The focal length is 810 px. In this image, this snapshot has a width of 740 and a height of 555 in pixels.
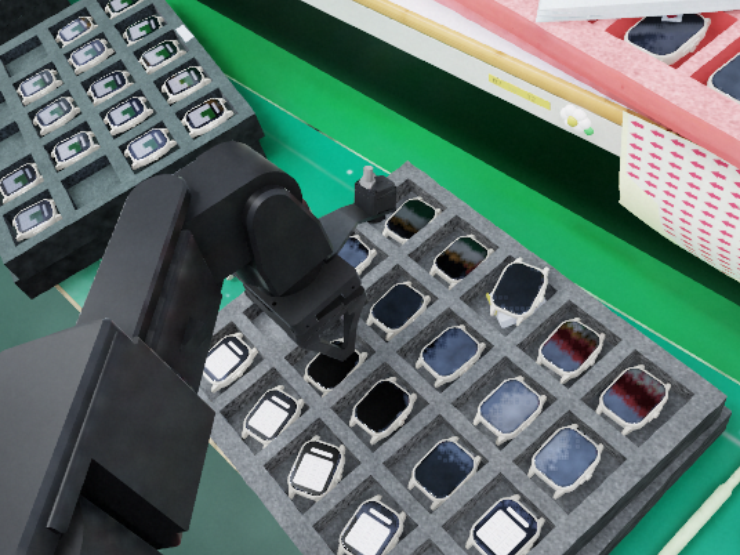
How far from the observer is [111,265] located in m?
0.478

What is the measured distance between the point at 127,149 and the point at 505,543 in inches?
23.49

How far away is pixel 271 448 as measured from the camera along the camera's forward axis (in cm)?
66.2

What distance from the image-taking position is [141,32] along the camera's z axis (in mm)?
1026

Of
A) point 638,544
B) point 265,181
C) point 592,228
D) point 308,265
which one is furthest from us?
point 592,228

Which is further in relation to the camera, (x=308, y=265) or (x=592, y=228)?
(x=592, y=228)

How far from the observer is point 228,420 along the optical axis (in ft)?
2.320

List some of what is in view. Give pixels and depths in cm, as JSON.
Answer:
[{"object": "watch", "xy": [576, 349], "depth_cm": 66.4}, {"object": "beige smartwatch", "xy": [494, 534], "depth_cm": 59.5}]

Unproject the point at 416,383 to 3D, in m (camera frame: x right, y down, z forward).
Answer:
(0.038, 0.087, 0.668)

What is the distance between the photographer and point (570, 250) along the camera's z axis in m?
0.798

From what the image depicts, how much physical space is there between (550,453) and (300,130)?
51.5 cm

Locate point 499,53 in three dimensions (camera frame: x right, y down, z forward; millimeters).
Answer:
(96, -167, 619)

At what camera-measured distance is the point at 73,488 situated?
34.4cm

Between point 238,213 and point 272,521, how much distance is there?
108.4 centimetres

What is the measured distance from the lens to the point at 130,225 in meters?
0.502

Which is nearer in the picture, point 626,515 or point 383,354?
point 626,515

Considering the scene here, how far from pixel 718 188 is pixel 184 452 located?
14.92 inches

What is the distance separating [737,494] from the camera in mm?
642
